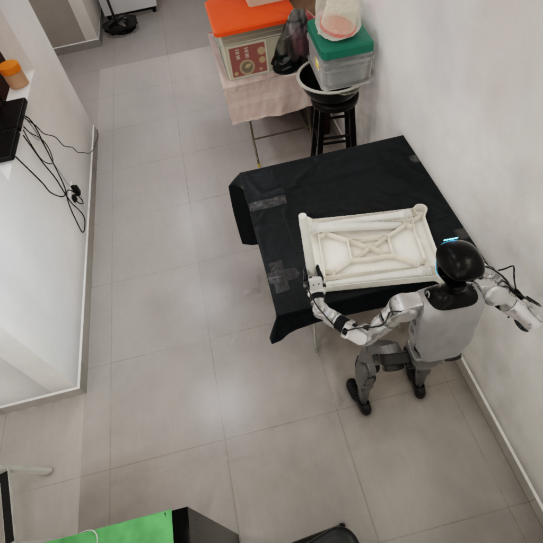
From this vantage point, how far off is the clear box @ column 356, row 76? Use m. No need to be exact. 2.4
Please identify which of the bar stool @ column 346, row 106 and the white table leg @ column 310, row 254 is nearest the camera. white table leg
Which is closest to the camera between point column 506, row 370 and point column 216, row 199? point column 506, row 370
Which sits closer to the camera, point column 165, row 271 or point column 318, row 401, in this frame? point column 318, row 401
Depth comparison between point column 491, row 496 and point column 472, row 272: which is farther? point column 491, row 496
